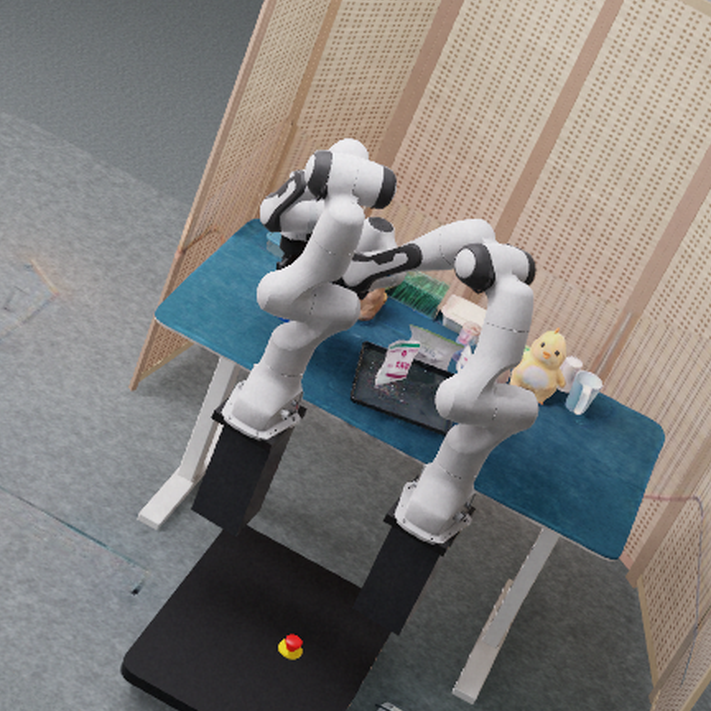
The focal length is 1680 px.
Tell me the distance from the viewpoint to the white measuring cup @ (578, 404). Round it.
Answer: Relative to the camera, the white measuring cup @ (578, 404) sits at a depth of 4.7 metres.
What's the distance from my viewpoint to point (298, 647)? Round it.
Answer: The camera sees point (298, 647) at a depth of 4.1 metres.
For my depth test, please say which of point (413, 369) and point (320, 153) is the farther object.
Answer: Given point (413, 369) and point (320, 153), the farther one from the lens is point (413, 369).
